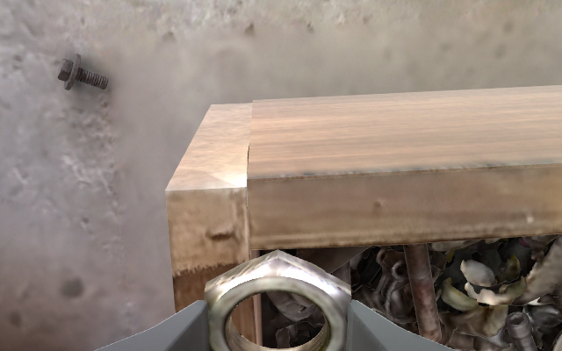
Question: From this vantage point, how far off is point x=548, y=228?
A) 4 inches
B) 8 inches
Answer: B)

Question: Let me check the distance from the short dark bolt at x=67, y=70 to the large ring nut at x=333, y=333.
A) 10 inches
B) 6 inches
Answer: A)

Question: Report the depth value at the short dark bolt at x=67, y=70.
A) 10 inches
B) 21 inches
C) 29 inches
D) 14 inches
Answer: D)

